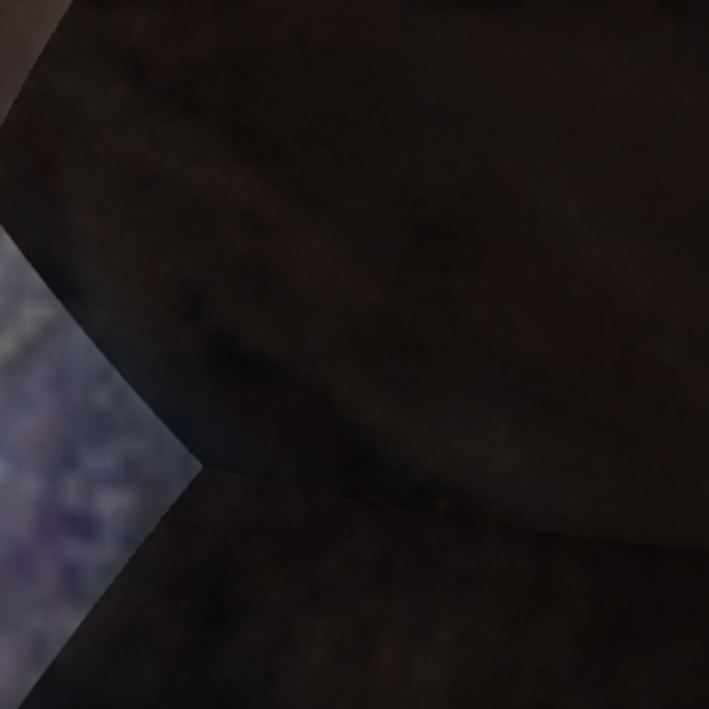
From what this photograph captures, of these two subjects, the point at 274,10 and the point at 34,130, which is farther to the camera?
the point at 34,130

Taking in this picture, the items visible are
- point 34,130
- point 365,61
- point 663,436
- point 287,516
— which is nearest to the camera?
point 365,61

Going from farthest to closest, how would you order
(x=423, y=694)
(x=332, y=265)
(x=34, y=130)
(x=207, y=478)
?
(x=207, y=478) → (x=34, y=130) → (x=423, y=694) → (x=332, y=265)

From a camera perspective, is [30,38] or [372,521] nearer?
[30,38]

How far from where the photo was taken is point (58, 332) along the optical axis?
54.0 centimetres

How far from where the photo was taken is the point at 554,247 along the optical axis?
190mm

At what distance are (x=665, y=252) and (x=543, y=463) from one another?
14.3 cm

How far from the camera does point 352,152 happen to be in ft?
0.69

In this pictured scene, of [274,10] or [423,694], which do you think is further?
[423,694]

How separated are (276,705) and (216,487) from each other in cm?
27.4

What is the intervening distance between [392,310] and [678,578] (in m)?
0.20

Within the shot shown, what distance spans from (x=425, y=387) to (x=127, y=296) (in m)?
0.24

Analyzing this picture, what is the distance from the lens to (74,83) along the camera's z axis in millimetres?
269

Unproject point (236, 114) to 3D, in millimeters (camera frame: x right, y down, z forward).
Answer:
(-49, -98, 226)

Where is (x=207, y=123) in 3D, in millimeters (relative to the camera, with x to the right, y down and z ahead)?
(-64, -100, 239)

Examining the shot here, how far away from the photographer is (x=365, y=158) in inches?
8.20

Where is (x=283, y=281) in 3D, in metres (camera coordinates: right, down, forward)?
(-0.035, -0.036, 0.292)

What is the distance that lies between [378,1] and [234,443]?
0.41m

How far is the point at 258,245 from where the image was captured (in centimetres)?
28.2

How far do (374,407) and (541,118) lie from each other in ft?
0.66

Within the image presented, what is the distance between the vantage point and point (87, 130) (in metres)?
0.29

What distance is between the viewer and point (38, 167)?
1.168ft

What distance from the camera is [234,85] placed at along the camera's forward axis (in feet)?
0.71
